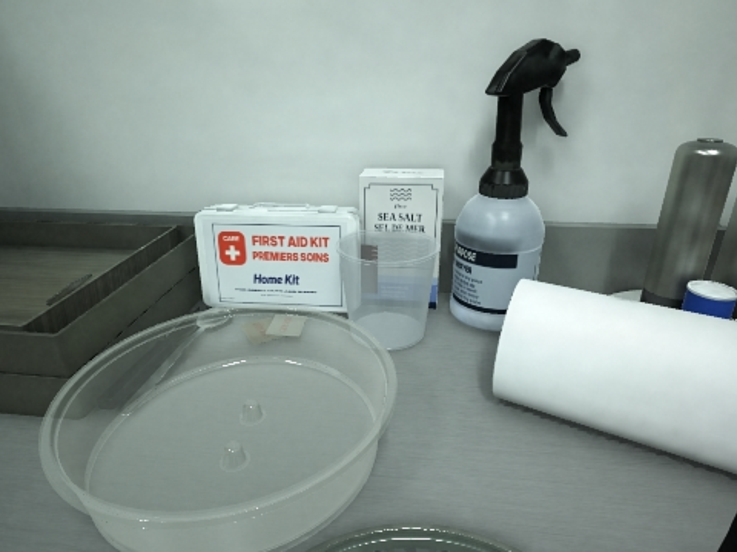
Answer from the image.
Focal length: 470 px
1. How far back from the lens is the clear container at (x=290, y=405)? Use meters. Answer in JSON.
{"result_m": 0.430}
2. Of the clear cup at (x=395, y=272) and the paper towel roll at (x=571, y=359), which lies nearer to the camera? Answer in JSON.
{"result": "paper towel roll"}
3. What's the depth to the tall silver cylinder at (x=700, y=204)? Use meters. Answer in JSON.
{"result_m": 0.447}
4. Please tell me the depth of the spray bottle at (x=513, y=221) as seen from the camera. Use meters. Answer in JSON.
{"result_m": 0.505}
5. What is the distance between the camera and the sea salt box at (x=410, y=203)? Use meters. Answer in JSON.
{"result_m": 0.555}
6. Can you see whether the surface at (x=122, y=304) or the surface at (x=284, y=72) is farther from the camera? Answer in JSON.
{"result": "surface at (x=284, y=72)"}
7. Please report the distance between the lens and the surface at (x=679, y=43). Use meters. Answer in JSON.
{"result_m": 0.520}
